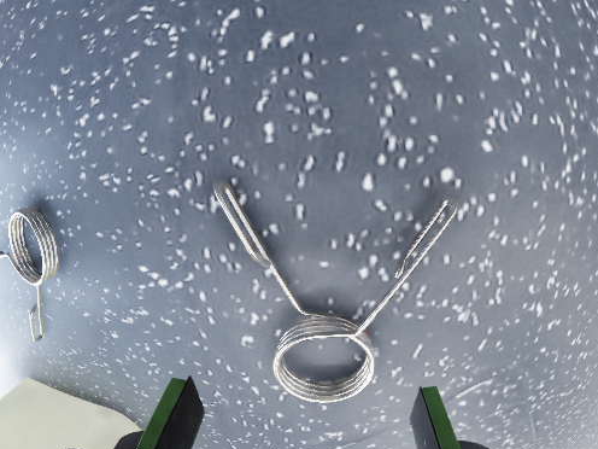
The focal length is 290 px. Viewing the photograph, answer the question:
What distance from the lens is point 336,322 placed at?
146mm

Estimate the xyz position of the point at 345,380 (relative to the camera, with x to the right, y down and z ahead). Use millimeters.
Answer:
(28, 99, 164)

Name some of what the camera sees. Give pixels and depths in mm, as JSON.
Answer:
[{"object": "silver spring clip", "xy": [314, 330], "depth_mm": 141}]

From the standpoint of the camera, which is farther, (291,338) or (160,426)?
(291,338)

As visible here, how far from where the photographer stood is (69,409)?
0.642ft

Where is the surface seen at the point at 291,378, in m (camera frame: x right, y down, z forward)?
(-0.006, 0.094, 0.160)

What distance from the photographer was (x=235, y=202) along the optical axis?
0.462 feet

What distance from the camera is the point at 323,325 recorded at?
145 mm

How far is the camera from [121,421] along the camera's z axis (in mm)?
201

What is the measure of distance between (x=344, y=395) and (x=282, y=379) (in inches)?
1.54

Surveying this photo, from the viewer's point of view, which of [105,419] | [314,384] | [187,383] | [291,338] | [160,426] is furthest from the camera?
[105,419]

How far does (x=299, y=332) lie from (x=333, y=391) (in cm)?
5.4

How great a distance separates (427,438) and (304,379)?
0.109m

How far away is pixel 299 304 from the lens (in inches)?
6.06

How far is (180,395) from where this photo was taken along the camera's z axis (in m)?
0.085

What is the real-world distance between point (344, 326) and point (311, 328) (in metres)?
0.017

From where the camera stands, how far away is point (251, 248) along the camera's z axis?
0.133m

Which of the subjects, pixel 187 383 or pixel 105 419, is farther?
pixel 105 419
